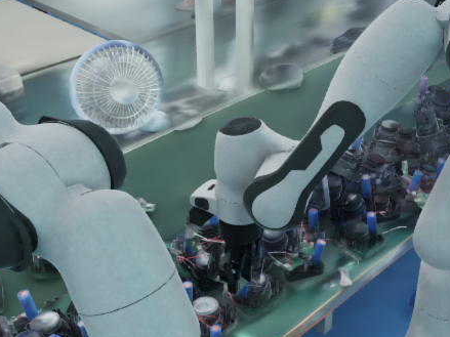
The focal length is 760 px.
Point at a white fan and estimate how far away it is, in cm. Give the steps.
Location: (132, 81)
Edge pixels: (69, 97), (163, 81)
Span in the image = sqrt((163 - 69)**2 + (97 - 81)**2) = 95 px
Real span ~ 25.5 cm
Distance = focal length * real span / span in the image = 760 * 25.5 / 95 = 204.0 cm
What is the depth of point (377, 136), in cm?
219.9
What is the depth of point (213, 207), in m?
1.31
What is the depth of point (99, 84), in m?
2.02
